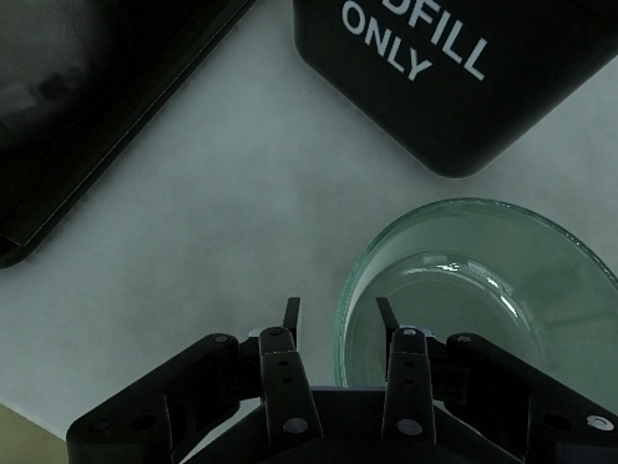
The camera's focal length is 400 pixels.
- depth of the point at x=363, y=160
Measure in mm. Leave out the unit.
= 273
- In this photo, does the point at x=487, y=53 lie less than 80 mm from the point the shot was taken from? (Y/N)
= N
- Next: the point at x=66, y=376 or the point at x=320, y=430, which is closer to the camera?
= point at x=320, y=430
